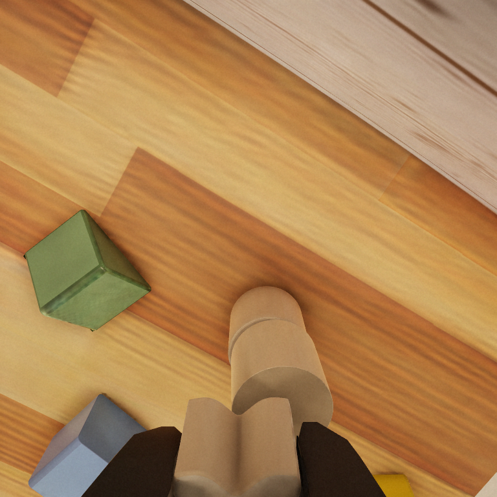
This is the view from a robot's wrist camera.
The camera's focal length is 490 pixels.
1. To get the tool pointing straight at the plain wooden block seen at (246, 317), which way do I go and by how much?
0.1 centimeters right; 0.7 centimeters up
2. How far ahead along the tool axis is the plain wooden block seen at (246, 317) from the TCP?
5.8 centimeters
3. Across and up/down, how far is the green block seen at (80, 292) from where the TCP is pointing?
5.7 centimeters left; 1.4 centimeters up
